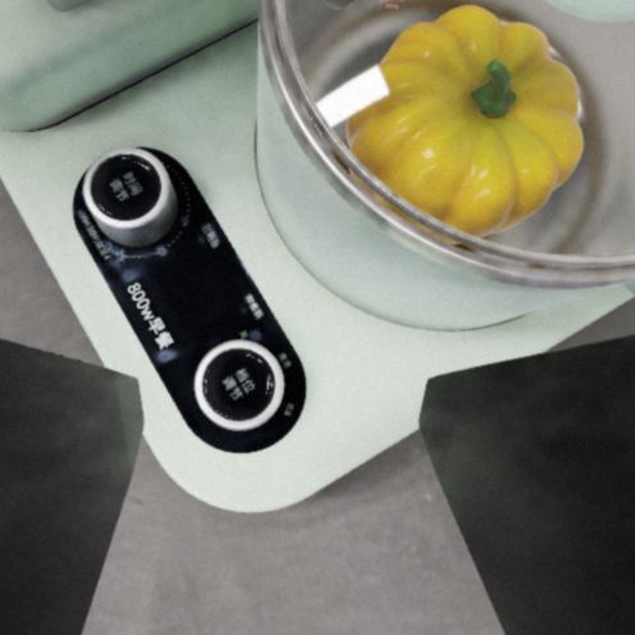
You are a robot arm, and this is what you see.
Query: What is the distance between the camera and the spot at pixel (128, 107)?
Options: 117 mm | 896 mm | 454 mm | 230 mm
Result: 230 mm
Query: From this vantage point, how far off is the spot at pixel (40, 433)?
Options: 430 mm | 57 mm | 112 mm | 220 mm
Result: 57 mm
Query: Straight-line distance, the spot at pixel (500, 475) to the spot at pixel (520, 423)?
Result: 10 mm
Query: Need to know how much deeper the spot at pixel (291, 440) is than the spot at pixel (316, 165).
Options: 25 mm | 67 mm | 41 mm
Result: 67 mm
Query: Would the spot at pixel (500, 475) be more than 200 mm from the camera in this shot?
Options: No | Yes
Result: No
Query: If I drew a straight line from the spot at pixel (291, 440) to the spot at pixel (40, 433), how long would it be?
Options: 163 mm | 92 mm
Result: 163 mm
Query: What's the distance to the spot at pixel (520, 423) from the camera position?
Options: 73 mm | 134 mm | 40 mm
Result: 73 mm
